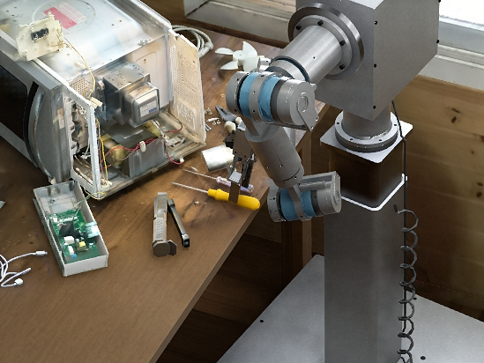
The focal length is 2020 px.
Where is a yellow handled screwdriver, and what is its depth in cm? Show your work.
Location: (218, 195)
Opposite edges: (171, 183), (260, 205)
Span in the image = sqrt((260 - 171)^2 + (205 - 183)^2) = 92 px
Actual span ≈ 21.7 cm
Distance = focal length * actual span / span in the image = 2020 * 21.7 / 92 = 476.5 cm
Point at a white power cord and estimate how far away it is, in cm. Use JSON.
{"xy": [203, 52], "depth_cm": 492.2}
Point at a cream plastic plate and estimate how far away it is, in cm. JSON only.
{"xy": [30, 45], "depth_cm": 440.2}
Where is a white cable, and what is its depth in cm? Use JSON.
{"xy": [19, 282], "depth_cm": 430.2}
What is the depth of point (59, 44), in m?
4.423
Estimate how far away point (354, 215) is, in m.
4.362
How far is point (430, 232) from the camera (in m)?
5.304
